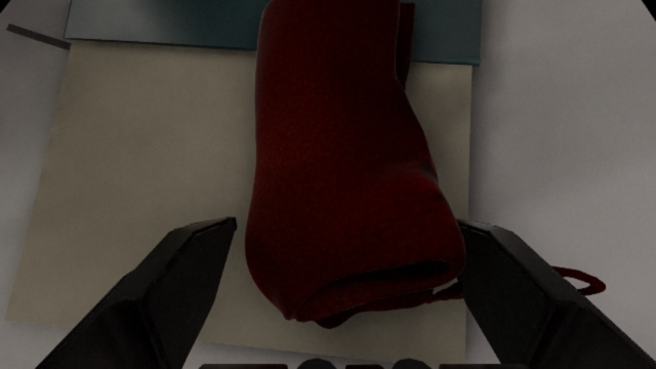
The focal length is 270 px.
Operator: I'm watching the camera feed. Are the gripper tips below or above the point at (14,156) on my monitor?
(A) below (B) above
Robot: (A) below
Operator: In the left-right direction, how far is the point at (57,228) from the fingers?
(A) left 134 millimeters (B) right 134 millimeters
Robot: (A) left 134 millimeters
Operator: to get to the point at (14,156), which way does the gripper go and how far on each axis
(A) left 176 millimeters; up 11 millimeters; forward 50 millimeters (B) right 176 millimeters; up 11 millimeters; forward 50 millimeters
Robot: (A) left 176 millimeters; up 11 millimeters; forward 50 millimeters
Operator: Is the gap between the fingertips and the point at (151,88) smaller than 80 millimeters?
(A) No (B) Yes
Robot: (A) No
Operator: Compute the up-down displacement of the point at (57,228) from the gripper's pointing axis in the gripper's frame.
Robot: Down 15 millimeters
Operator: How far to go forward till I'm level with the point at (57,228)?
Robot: 18 millimeters
